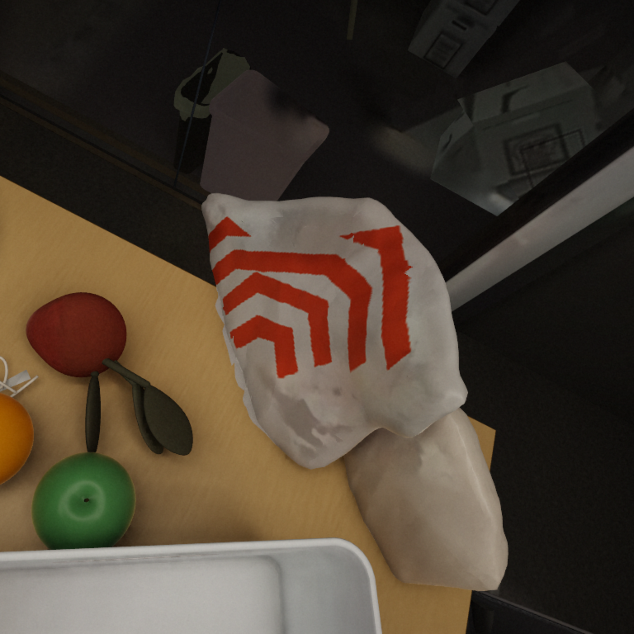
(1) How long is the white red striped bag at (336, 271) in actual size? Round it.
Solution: close to 38 cm
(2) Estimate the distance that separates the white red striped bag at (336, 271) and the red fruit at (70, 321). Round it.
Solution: They're about 24 cm apart.
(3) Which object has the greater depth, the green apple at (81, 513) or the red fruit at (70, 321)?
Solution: It's the red fruit.
